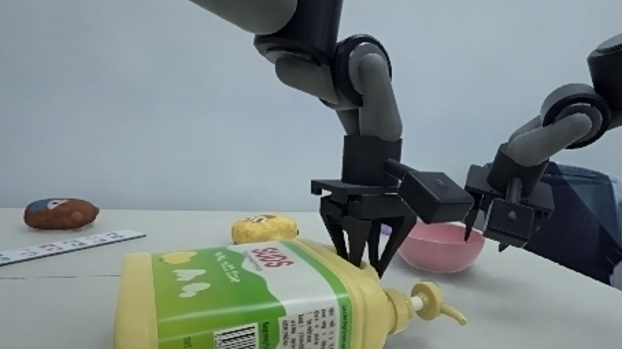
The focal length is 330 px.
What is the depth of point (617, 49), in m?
0.299
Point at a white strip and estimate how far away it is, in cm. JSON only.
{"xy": [29, 251], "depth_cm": 44.4}
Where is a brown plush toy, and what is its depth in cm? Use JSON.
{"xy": [36, 212], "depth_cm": 53.1}
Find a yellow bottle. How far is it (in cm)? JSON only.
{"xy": [218, 301], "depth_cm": 19.9}
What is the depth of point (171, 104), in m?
0.722
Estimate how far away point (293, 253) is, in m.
0.284
